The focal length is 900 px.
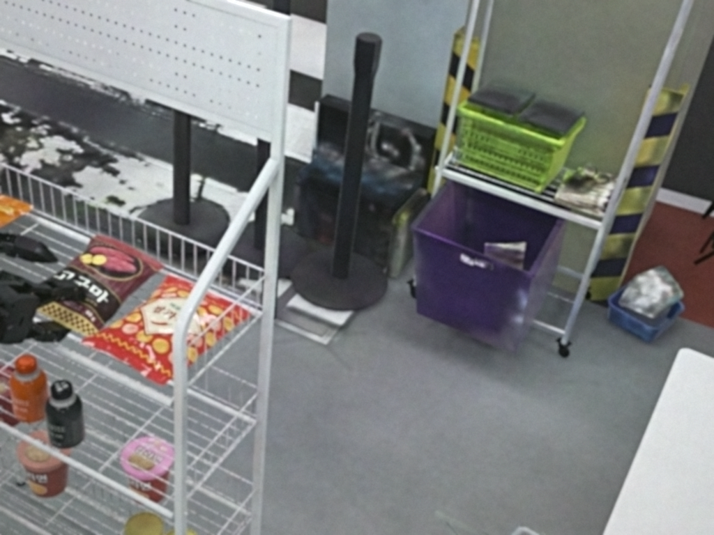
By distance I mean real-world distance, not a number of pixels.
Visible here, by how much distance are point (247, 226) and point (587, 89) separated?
49.25 inches

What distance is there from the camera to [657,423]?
1.721 metres

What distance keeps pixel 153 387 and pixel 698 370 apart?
146.7cm

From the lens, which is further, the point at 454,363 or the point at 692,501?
the point at 454,363

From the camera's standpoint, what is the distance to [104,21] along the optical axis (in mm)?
1378

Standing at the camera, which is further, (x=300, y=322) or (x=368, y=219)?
(x=368, y=219)

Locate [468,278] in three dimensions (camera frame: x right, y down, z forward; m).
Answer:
(0.322, 0.031, 2.613)

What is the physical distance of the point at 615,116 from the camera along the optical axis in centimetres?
271.5

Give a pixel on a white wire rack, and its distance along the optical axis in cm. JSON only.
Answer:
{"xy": [271, 45], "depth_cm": 125.6}

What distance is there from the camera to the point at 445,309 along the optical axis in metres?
2.725

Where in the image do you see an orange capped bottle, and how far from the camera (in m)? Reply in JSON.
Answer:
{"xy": [30, 378], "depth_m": 1.595}

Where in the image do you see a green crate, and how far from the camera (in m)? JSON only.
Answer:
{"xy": [488, 126], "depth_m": 2.658}

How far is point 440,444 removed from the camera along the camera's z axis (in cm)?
248.9

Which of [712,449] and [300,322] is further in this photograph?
[300,322]

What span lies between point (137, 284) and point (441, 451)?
1.217 meters

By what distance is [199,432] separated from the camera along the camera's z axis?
8.013 ft

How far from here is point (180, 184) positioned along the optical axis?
3.059 metres

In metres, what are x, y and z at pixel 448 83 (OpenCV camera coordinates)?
(0.294, -0.592, 2.893)

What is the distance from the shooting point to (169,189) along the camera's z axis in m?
3.385

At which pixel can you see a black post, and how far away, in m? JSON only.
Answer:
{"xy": [356, 286], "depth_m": 2.978}

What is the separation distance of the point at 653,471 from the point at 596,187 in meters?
1.257
